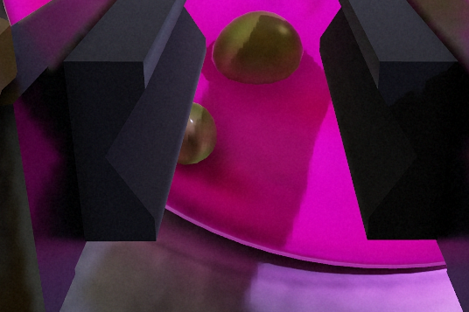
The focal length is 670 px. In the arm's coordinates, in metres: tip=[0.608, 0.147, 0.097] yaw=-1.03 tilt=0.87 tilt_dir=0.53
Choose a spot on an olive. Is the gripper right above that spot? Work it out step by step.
Olive: pixel (270, 61)
Where the gripper would land: (262, 38)
Offset right in the image ≈ 0.002 m
Offset up in the image ≈ -0.005 m
Image right, in the arm's axes = (cos(yaw), sin(yaw)) = (cos(-1.03), sin(-1.03)) = (0.515, -0.857)
Image up, in the arm's axes = (-sin(yaw), cos(yaw)) = (0.857, 0.515)
Move = offset right * image right + offset up * image up = 0.002 * (0.515, -0.857) + (-0.005) * (0.857, 0.515) = (-0.003, -0.004) m
Target = tip + move = (0.608, 0.147) + (-0.003, -0.004) = (0.605, 0.143) m
Distance to move = sqrt((-0.003)^2 + (-0.004)^2) = 0.005 m
Lined up (within 0.02 m)? 0.005 < 0.02, so yes
